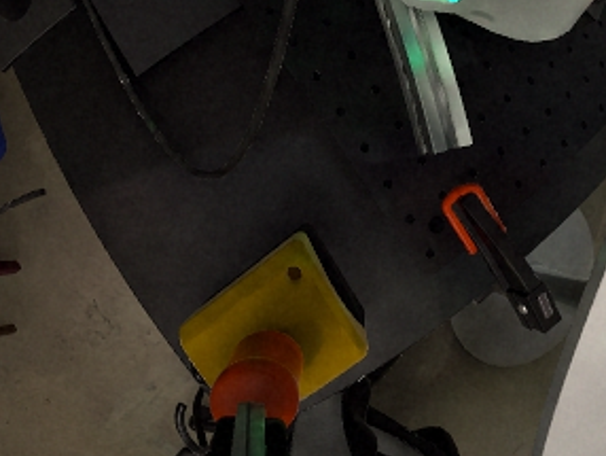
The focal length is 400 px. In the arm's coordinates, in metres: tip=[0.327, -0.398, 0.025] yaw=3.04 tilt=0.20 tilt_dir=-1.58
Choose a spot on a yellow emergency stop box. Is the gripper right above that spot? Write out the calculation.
Yellow emergency stop box: pixel (333, 331)
Where the gripper would land: (254, 407)
Gap right in the image ≈ 0.035 m
Gap up in the image ≈ 0.016 m
Image right, in the arm's axes = (cos(yaw), sin(yaw)) = (cos(3.04), sin(3.04)) = (-0.995, 0.101)
Image up, in the arm's axes = (-sin(yaw), cos(yaw)) = (-0.101, -0.995)
Move = gap right × image right + gap up × image up = 0.035 × (-0.995, 0.101) + 0.016 × (-0.101, -0.995) = (-0.036, -0.012) m
Target = tip + move = (0.327, -0.398) + (-0.036, -0.012) = (0.291, -0.410) m
Length of the move = √((-0.036)² + (-0.012)²) = 0.038 m
Lined up (within 0.02 m)? 0.038 ≥ 0.02, so no
